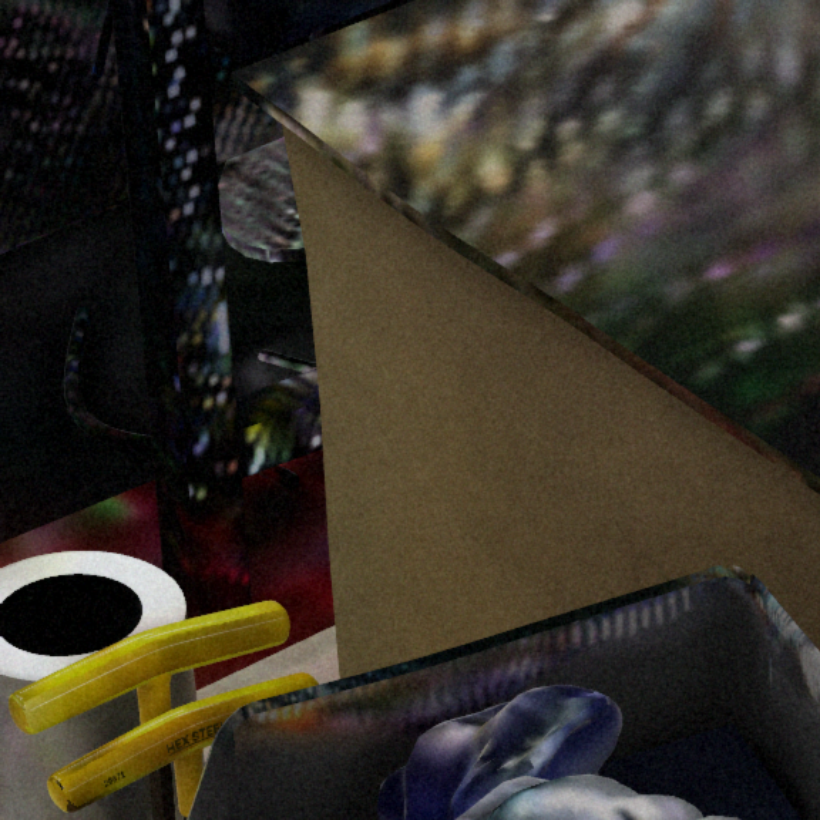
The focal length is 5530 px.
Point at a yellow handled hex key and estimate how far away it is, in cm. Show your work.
Pixel: (194, 644)
Endpoints: (24, 733), (285, 609)
Size in the image = √((285 − 24)² + (733 − 609)²) = 289 px
Physical size ≈ 12.4 cm
Distance = focal length × physical size / size in the image = 5530 × 12.4 / 289 = 237.3 cm
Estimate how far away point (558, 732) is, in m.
2.01
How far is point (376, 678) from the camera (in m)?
2.07
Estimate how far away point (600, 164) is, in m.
2.33
